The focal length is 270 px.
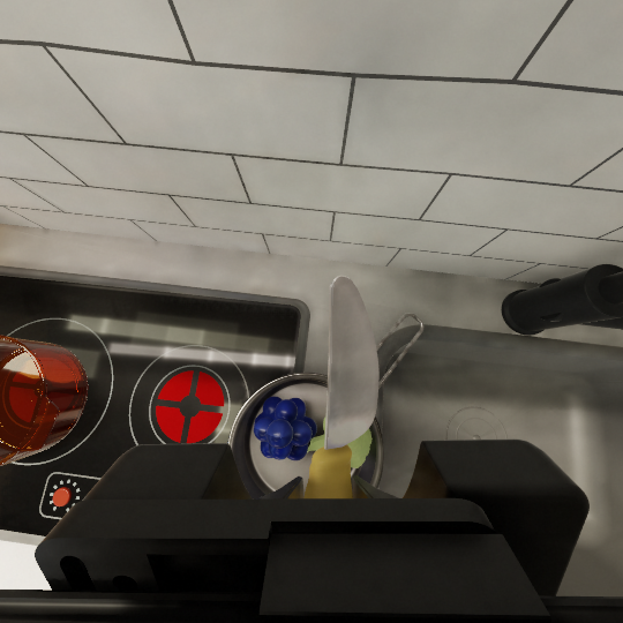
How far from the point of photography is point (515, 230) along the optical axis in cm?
15.4

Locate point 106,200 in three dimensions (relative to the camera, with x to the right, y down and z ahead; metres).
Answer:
(-0.134, -0.073, 0.175)

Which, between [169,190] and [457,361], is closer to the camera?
[169,190]

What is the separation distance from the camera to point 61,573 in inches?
1.41

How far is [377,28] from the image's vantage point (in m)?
0.072

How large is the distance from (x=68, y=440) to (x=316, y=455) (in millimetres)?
199

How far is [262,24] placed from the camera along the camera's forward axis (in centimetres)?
7.4

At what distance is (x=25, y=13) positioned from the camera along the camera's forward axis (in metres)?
0.078

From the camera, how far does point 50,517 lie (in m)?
0.185

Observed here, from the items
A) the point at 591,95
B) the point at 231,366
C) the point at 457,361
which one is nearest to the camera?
the point at 591,95

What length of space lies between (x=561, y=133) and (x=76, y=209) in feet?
0.900

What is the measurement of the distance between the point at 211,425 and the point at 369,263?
0.177 metres

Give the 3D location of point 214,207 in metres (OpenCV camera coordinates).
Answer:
(-0.061, -0.065, 0.168)

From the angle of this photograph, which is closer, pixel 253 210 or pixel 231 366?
pixel 253 210

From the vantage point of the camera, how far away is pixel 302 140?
11.0cm

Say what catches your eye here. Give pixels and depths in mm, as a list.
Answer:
- clear amber toy casserole (27,393): 200 mm
- blue toy grapes (287,417): 174 mm
- toy knife (359,381): 115 mm

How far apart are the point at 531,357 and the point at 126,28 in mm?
301

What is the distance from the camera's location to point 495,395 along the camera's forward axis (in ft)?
0.880
